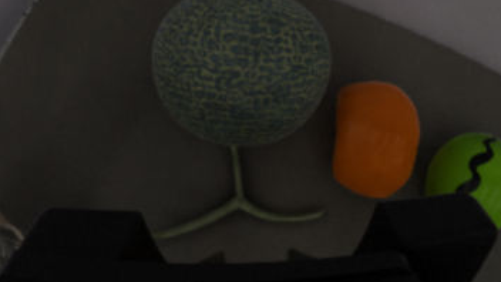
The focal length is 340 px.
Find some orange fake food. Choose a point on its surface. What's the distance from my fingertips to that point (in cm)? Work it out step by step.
Where the fingertips would meet: pixel (256, 257), depth ≈ 15.5 cm
Orange fake food: pixel (375, 170), depth ≈ 22.0 cm
Ahead = object depth - fingertip depth = 22.0 - 15.5 = 6.5 cm
Right of the fingertips ≈ 8.2 cm
Down from the fingertips ≈ -3.2 cm
Total distance = √(ahead² + right² + down²) = √(6.5² + 8.2² + (-3.2)²) = 10.9 cm
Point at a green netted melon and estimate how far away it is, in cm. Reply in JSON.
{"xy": [264, 59], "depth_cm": 18.1}
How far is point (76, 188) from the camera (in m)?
0.277
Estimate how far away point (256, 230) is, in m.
0.267
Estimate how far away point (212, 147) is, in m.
0.287
